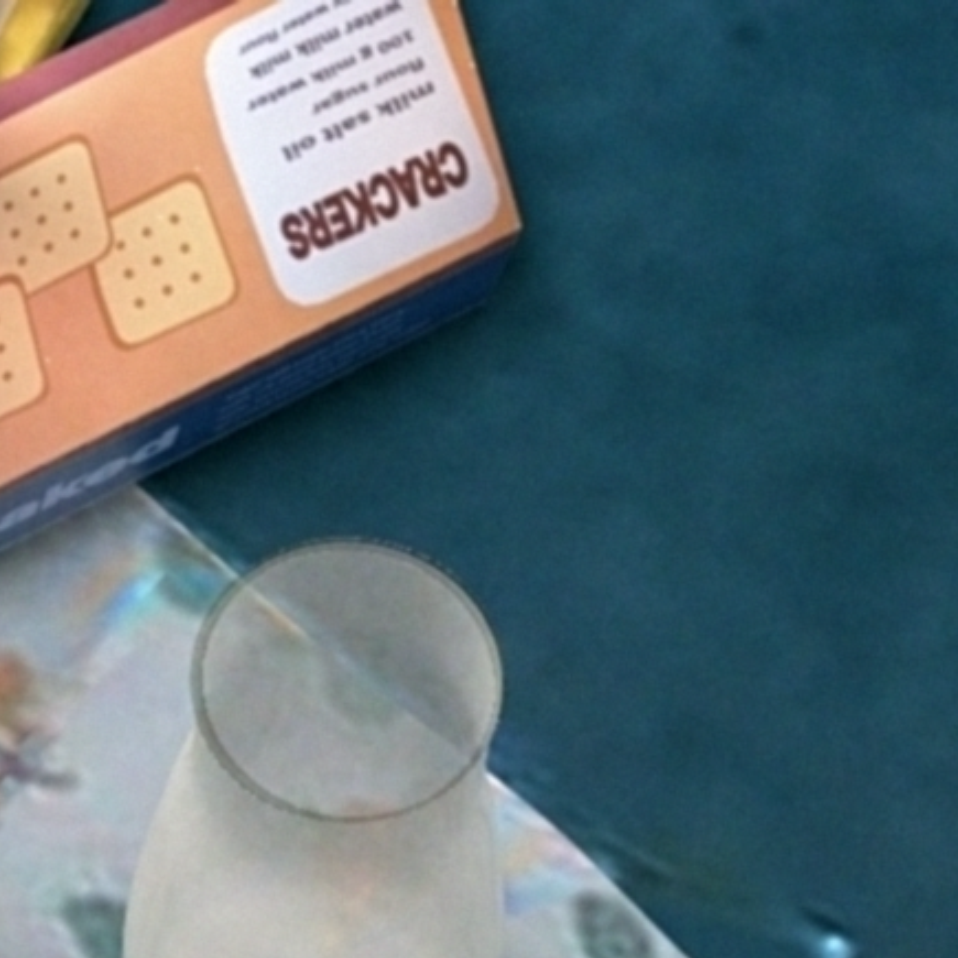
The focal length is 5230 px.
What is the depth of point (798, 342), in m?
1.24
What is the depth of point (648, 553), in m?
1.22
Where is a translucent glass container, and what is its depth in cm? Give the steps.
Position in the image: (388, 688)
Edge pixels: (136, 867), (501, 867)
Span in the image = 501 - 136 = 365 px
True span ≈ 7.7 cm
Distance from the camera = focal length · true span / span in the image = 5230 · 7.7 / 365 = 110.3 cm
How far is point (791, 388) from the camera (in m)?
1.24
